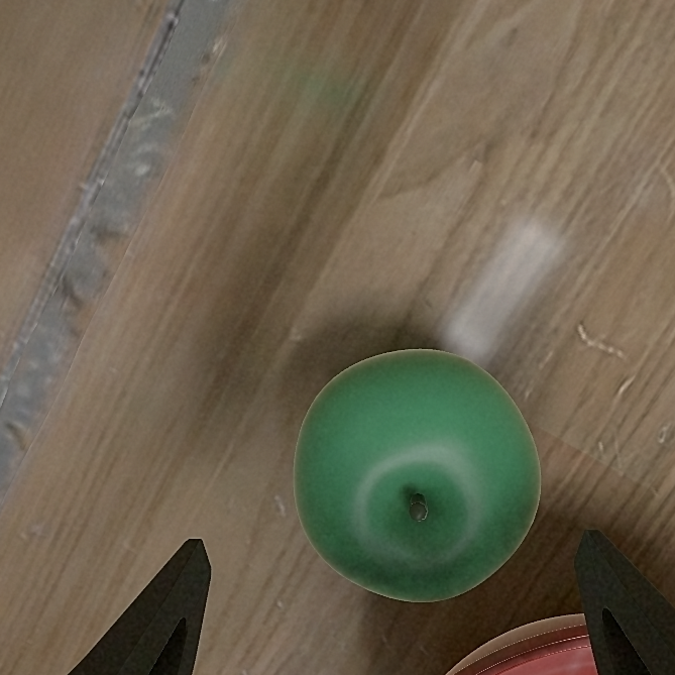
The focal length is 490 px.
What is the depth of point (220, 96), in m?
0.163
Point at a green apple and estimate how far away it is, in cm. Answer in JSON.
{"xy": [434, 453], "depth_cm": 11.4}
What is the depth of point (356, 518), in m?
0.117
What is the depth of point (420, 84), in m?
0.162
